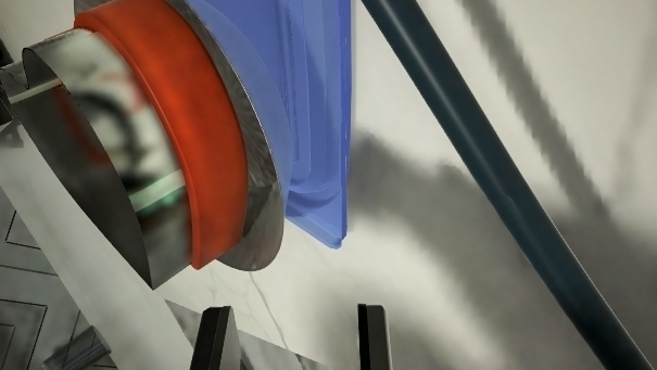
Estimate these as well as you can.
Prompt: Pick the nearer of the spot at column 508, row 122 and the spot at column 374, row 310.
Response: the spot at column 374, row 310

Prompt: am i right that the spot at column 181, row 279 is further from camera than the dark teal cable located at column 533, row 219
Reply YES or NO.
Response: YES

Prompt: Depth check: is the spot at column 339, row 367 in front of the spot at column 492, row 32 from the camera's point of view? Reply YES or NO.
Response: NO

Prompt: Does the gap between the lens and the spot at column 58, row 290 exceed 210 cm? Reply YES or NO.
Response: NO

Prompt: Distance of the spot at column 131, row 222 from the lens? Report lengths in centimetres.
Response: 22.2 cm

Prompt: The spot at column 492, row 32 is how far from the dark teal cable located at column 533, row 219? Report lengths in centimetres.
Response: 5.6 cm

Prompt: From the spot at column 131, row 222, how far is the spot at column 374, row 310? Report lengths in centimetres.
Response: 14.4 cm

